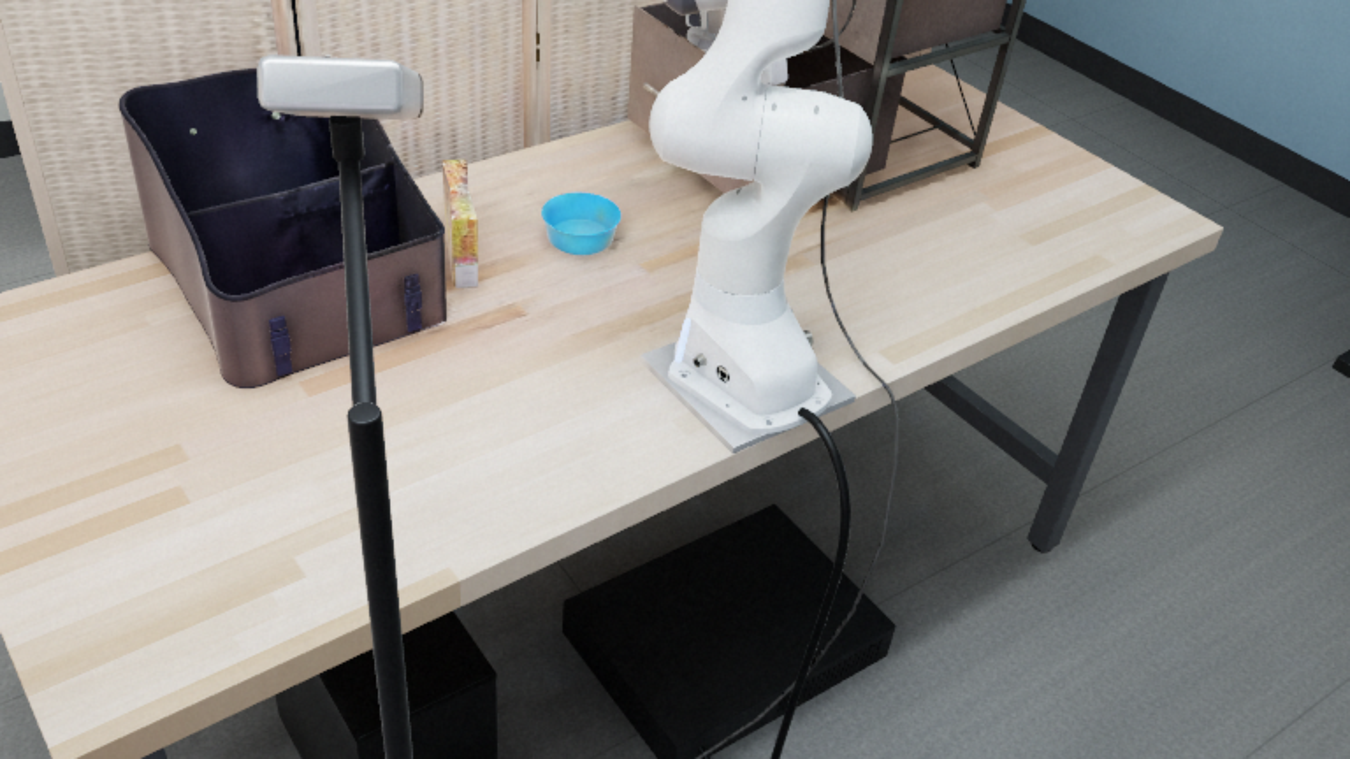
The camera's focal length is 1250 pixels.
**Is the blue bowl's width under 0.62 feet? Answer yes or no.**
Yes

**camera to the blue bowl distance pls
[feet] Round it. Spell it out.**
Six feet

